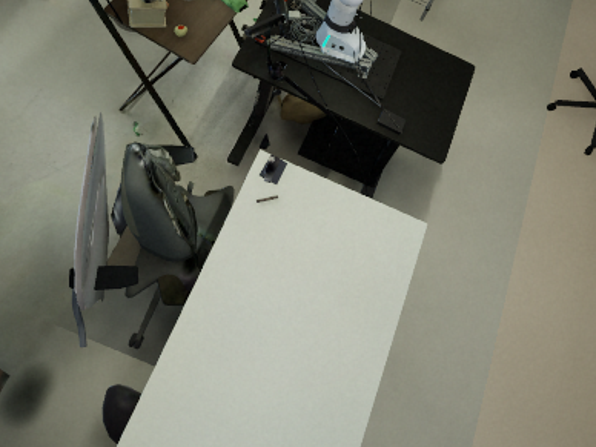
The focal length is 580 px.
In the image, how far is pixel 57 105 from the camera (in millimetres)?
3092

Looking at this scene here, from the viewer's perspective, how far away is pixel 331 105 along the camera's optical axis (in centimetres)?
251.1

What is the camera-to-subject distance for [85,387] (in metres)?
2.551

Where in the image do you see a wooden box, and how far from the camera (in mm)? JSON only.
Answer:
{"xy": [148, 17], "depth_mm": 2485}

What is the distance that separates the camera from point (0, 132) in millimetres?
2965

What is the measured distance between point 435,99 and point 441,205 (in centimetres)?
83.7

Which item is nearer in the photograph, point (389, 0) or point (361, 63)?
point (361, 63)

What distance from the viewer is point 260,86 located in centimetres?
298.8

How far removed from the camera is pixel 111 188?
116.62 inches

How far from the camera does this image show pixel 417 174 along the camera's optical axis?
3.376m

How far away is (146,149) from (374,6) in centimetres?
233.7

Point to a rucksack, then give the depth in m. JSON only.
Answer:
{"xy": [155, 189], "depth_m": 2.057}

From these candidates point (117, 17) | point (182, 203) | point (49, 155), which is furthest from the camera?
point (49, 155)

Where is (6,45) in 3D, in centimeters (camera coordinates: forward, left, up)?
(317.7, 155.3, 94.9)

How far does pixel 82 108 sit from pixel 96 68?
0.878ft

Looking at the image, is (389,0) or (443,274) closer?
(443,274)

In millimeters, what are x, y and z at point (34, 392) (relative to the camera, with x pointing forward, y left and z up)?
(2503, 1141, -732)

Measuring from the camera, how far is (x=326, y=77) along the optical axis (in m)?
2.568

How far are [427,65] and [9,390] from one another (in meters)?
2.353
